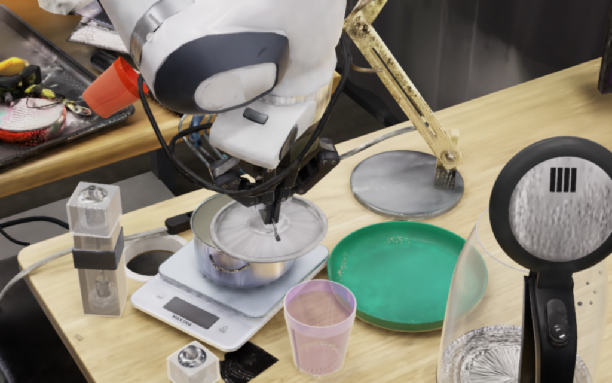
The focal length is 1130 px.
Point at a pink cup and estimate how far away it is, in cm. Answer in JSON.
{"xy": [327, 315], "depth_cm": 120.8}
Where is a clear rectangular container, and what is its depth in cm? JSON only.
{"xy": [99, 227], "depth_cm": 118.4}
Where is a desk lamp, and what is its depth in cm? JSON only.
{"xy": [435, 193], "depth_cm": 144.4}
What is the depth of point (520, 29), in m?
2.486
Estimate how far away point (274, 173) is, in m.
1.066
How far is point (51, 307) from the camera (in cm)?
127.4
